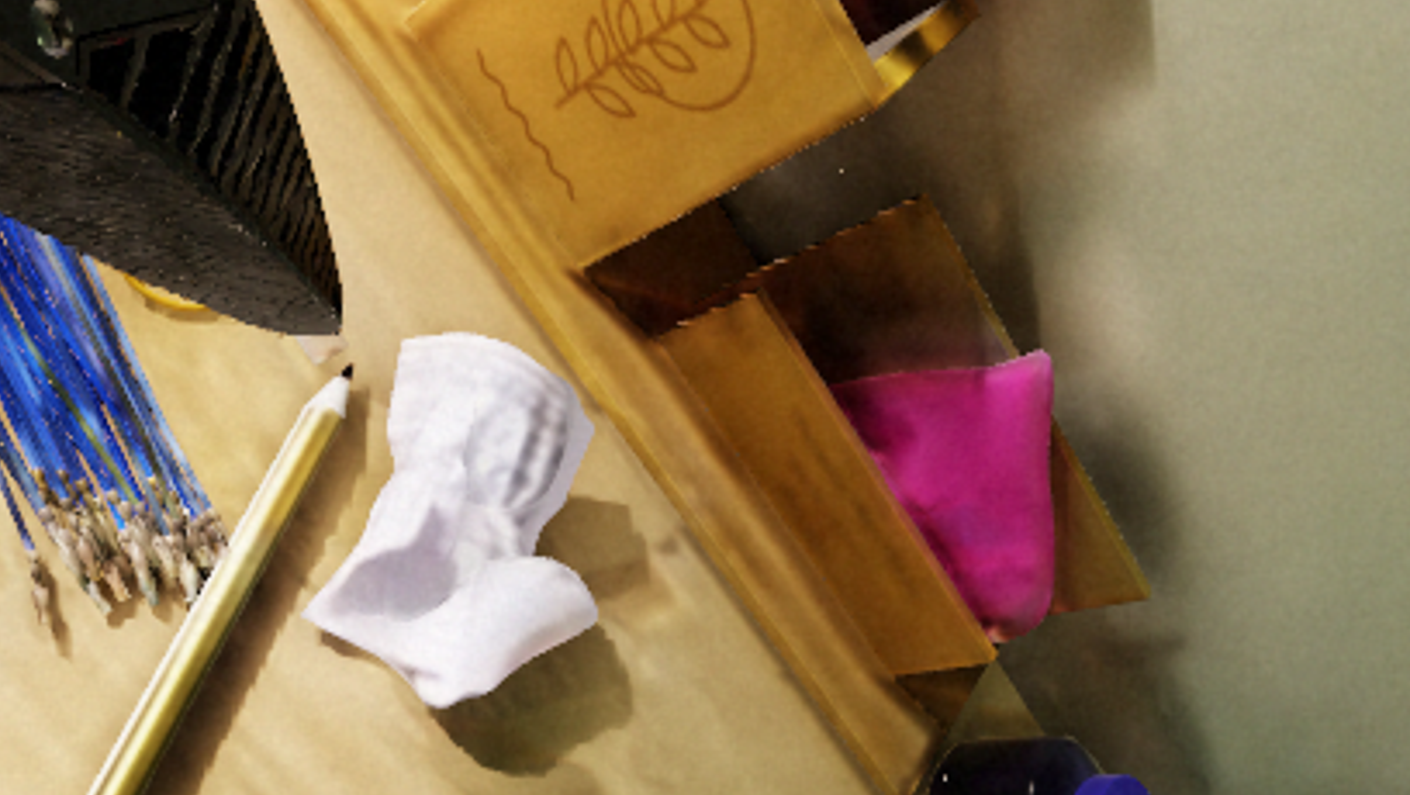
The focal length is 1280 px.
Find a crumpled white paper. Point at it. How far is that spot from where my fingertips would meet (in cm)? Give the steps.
Where the fingertips would meet: at (354, 669), depth ~ 19.7 cm
Crumpled white paper: at (464, 589), depth ~ 30.0 cm
Forward = object depth - fingertip depth = 30.0 - 19.7 = 10.3 cm
Right of the fingertips ~ -1.4 cm
Down from the fingertips ~ -1.1 cm
Total distance = sqrt(forward**2 + right**2 + down**2) = sqrt(10.3**2 + (-1.4)**2 + (-1.1)**2) = 10.5 cm
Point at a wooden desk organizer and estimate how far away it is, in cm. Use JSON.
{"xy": [713, 32], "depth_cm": 27.6}
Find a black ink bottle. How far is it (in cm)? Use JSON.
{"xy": [1014, 786], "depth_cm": 39.7}
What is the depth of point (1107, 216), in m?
0.330
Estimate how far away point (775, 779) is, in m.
0.376
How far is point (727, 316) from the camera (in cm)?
34.0
